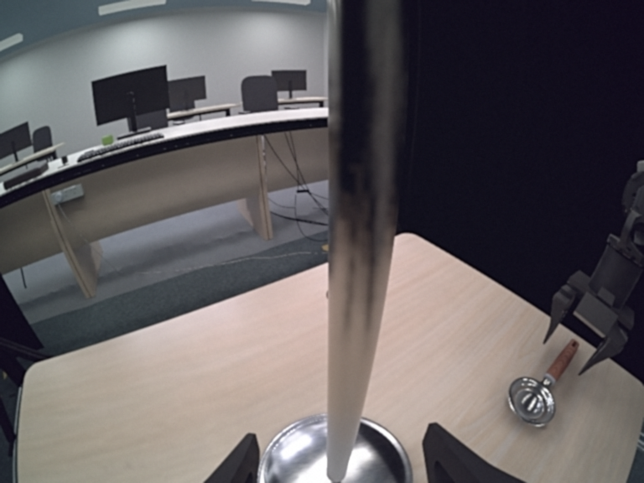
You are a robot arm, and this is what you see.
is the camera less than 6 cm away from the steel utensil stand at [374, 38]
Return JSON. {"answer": true}
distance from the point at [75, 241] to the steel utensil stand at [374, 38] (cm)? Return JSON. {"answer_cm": 168.5}
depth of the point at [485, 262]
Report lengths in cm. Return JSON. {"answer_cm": 120.3}
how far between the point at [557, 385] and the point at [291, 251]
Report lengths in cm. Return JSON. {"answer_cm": 153.4}
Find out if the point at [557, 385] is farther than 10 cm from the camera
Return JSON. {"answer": true}
